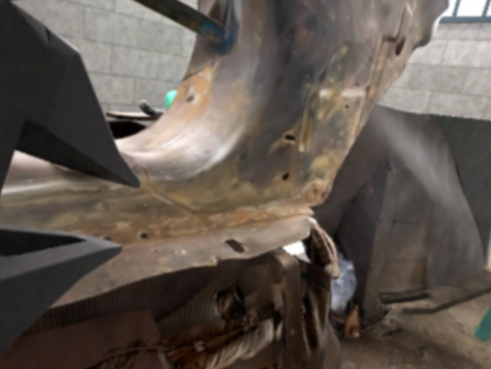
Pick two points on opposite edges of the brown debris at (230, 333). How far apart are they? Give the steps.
Real span: about 7.7 cm
Edge pixels: (220, 314), (244, 359)
Span in pixels = sqrt((244 - 220)^2 + (359 - 314)^2) = 51 px
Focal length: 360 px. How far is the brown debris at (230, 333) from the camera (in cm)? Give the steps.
Depth = focal length * real span / span in pixels = 360 * 7.7 / 51 = 54.4 cm
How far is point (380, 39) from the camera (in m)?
0.493
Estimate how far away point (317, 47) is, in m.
0.435
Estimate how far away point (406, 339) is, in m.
0.974
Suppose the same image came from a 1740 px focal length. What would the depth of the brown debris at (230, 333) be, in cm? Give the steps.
Depth = focal length * real span / span in pixels = 1740 * 7.7 / 51 = 262.7 cm
